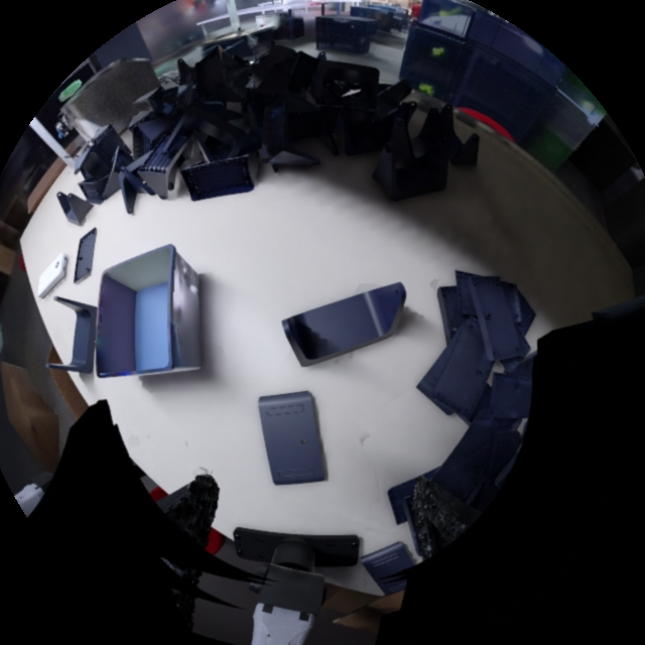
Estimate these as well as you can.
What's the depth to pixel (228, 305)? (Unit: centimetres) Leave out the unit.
35.3
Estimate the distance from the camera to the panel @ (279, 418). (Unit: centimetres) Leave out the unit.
30.9
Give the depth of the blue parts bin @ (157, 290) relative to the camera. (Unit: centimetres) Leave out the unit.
35.8
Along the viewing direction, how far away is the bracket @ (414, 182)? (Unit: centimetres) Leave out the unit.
38.3
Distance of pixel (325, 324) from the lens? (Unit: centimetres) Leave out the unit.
32.7
